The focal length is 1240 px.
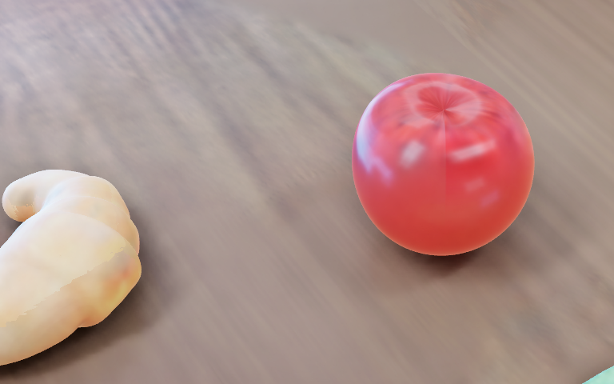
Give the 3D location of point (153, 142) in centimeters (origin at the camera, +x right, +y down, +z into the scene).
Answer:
(-4.4, -1.4, 35.6)

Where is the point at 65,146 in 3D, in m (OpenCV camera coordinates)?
(-0.069, -0.013, 0.356)

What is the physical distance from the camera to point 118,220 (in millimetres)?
307

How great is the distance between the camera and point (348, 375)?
29.6 cm

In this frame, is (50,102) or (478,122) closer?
(478,122)

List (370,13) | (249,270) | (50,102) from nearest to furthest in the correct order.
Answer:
(249,270) → (50,102) → (370,13)

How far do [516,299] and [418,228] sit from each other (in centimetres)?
3.4

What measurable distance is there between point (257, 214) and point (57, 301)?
0.07 meters

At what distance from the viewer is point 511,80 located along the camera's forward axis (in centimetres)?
37.0

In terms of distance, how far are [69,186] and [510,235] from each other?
115 millimetres

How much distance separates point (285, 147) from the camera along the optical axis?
353 mm

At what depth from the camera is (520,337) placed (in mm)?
303

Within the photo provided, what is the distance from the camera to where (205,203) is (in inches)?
13.32

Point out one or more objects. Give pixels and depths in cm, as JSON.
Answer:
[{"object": "red apple", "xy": [433, 173], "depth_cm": 29.2}, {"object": "croissant", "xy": [67, 234], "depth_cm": 29.7}]

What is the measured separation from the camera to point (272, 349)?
11.91 inches

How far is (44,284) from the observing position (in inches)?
11.51

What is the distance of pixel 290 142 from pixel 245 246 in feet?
0.14

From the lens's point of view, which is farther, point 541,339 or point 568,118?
point 568,118
